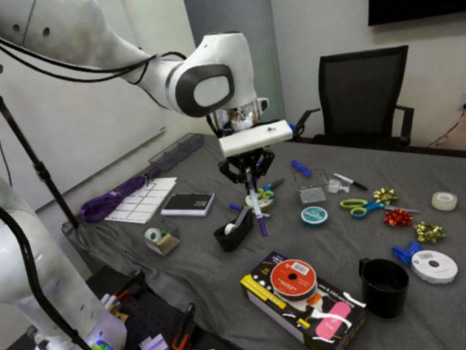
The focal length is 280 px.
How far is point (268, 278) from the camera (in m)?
0.696
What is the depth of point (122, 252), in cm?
98.6
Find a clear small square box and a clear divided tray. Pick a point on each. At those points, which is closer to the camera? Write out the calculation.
Clear small square box: at (317, 179), depth ≈ 100.7 cm
Clear divided tray: at (163, 159), depth ≈ 154.0 cm
Depths: 100.7 < 154.0
Closer to the camera: clear small square box
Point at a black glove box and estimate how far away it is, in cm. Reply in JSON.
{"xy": [324, 334], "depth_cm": 56.1}
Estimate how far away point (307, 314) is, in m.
0.596
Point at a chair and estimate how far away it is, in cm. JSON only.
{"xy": [355, 114], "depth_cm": 176.7}
